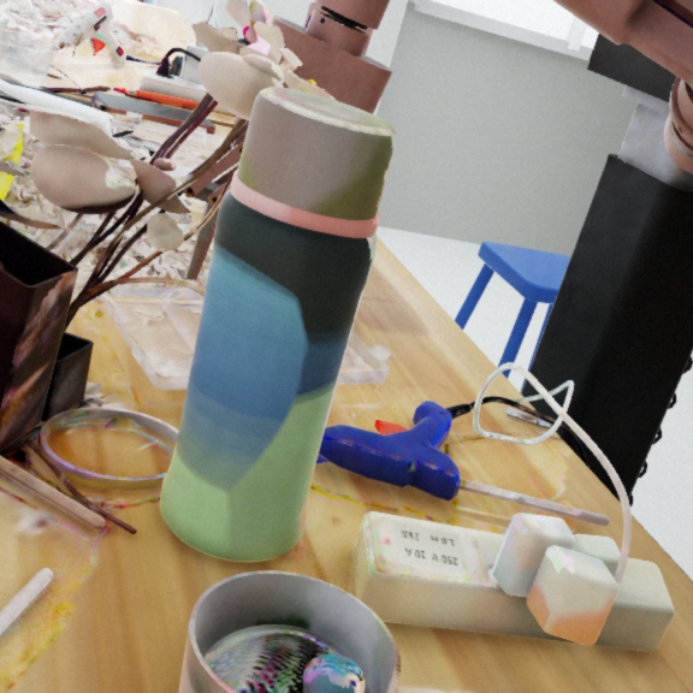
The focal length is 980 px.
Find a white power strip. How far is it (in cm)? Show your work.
Position in the image: (392, 550)
Opposite edges: (352, 555), (667, 591)
Size in pixels = √((667 - 352)² + (591 - 555)²) = 317 px
Real size ≈ 17.7 cm
Depth = focal length × real size / size in pixels = 980 × 17.7 / 317 = 54.7 cm
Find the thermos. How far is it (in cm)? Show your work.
Position in the image: (220, 497)
Opposite edges: (193, 354), (335, 391)
Size in pixels = √((335 - 193)² + (391 - 354)²) = 147 px
Real size ≈ 7.3 cm
Depth = focal length × real size / size in pixels = 980 × 7.3 / 147 = 48.7 cm
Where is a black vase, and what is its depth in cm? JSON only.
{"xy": [24, 307], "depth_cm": 49.7}
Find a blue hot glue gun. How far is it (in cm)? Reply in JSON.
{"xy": [356, 452], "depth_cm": 61.1}
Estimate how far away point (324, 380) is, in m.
0.48
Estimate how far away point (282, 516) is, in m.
0.51
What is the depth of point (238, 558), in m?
0.50
